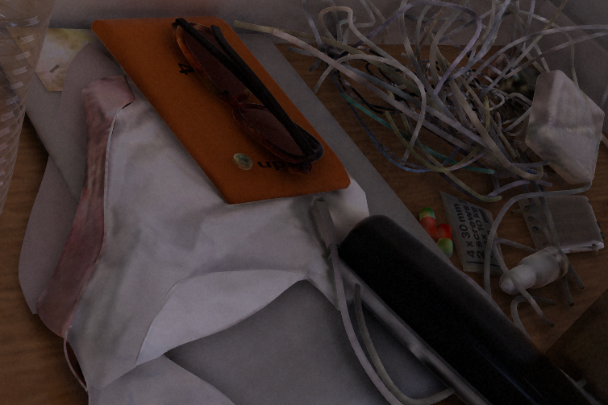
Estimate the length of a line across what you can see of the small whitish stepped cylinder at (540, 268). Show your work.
True span ≈ 2.2 cm
Edges: (533, 253), (547, 283)
Span in pixels = √((547 - 533)² + (283 - 253)²) = 33 px
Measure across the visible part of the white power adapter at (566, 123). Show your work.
True span ≈ 7.2 cm
Edges: (548, 171), (580, 89)
Span in pixels = √((580 - 548)² + (171 - 89)²) = 88 px
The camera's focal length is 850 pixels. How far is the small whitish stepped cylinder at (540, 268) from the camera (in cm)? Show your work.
Depth = focal length × true span / span in pixels = 850 × 2.2 / 33 = 56.7 cm
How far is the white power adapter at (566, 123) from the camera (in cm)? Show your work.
Depth = focal length × true span / span in pixels = 850 × 7.2 / 88 = 69.5 cm
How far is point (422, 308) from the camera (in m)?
0.446
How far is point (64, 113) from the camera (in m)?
0.484
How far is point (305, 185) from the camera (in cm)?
50.6
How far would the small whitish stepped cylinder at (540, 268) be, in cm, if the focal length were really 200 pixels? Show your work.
Depth = focal length × true span / span in pixels = 200 × 2.2 / 33 = 13.3 cm
